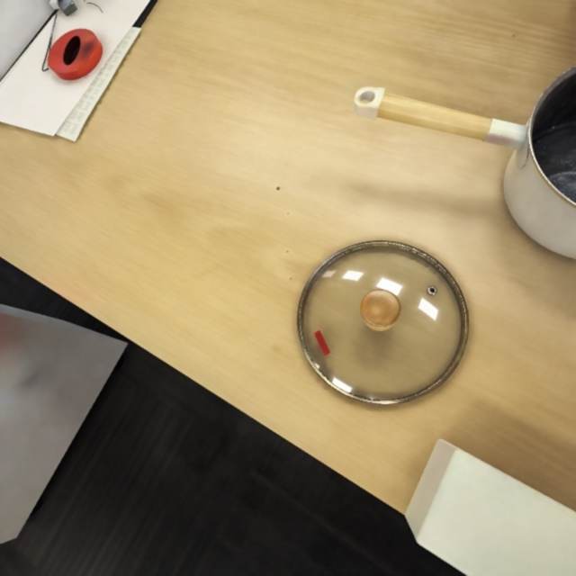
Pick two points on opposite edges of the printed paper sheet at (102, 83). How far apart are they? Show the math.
Actual size ≈ 20.3 cm
Opposite edges: (65, 137), (139, 32)
Size in pixels = √((139 - 65)² + (137 - 32)²) = 128 px
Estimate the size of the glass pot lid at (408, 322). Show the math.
Actual size ≈ 16.5 cm
Opposite edges: (297, 322), (468, 322)
Size in pixels = 468 - 297 = 171 px
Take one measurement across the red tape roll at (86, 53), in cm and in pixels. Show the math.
Actual size ≈ 8.6 cm
Opposite edges: (55, 74), (95, 34)
Size in pixels = √((95 - 55)² + (74 - 34)²) = 57 px
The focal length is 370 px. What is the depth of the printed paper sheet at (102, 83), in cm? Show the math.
Distance from the camera = focal length · actual size / size in pixels = 370 · 20.3 / 128 = 58.7 cm
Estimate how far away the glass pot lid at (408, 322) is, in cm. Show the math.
Distance from the camera = focal length · actual size / size in pixels = 370 · 16.5 / 171 = 35.7 cm
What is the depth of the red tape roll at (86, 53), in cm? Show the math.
Distance from the camera = focal length · actual size / size in pixels = 370 · 8.6 / 57 = 55.8 cm
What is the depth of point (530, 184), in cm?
32.7
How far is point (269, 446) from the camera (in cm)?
111.3
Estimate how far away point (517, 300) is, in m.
0.36
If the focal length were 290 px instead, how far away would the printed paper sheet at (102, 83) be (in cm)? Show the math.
Distance from the camera = focal length · actual size / size in pixels = 290 · 20.3 / 128 = 46.0 cm
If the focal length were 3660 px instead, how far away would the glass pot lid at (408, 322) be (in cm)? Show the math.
Distance from the camera = focal length · actual size / size in pixels = 3660 · 16.5 / 171 = 353.2 cm
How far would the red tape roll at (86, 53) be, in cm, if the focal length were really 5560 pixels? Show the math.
Distance from the camera = focal length · actual size / size in pixels = 5560 · 8.6 / 57 = 838.9 cm
